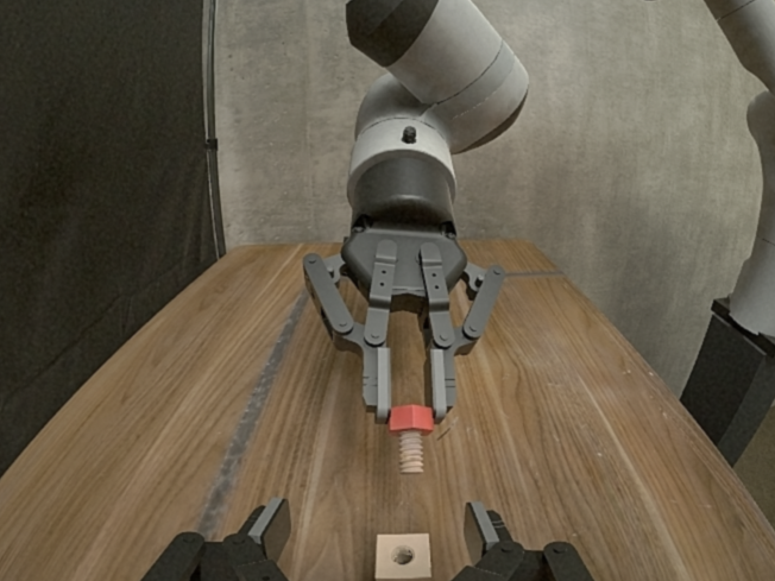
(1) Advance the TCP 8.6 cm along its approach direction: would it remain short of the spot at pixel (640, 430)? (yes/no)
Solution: yes
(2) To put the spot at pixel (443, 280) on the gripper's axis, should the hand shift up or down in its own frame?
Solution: In the tool frame, the vertical direction toward the spot at pixel (443, 280) is up.
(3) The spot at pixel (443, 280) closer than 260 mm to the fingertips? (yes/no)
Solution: yes
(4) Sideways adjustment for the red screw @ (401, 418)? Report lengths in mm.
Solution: Just about 12 mm to the right.
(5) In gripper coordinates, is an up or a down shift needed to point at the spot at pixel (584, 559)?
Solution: You'd move down.
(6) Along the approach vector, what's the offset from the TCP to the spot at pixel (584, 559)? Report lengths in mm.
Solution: 45 mm along the approach axis.
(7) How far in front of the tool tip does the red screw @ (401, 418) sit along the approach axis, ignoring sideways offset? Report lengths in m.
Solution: Roughly 0.016 m ahead of the tips.
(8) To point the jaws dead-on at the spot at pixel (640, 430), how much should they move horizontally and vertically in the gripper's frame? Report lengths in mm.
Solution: Move 256 mm to the right and 33 mm down.
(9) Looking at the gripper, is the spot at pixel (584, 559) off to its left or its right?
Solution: Hmm, right.
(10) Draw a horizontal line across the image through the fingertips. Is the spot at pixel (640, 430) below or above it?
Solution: The spot at pixel (640, 430) appears above the fingertips in the image.
